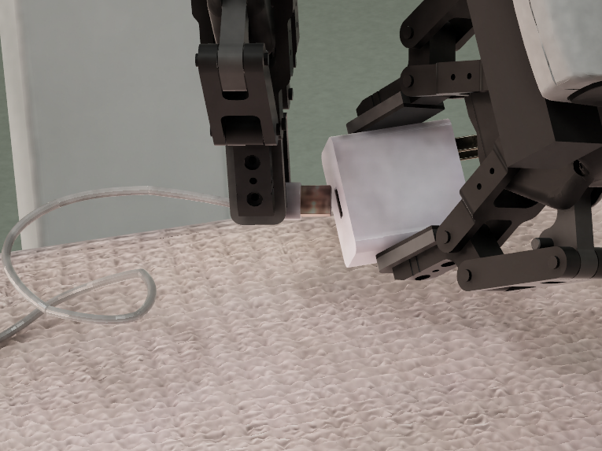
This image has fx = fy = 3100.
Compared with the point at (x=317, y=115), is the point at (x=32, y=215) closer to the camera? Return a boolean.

true

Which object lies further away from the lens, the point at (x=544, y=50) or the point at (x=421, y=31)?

the point at (x=421, y=31)

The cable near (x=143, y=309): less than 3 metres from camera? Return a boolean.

true

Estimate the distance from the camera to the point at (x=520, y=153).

1.07 metres

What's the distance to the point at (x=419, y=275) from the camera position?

1.22 metres

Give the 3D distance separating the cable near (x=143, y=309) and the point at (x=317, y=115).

1.94 metres

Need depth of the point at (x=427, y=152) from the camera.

1.23 metres

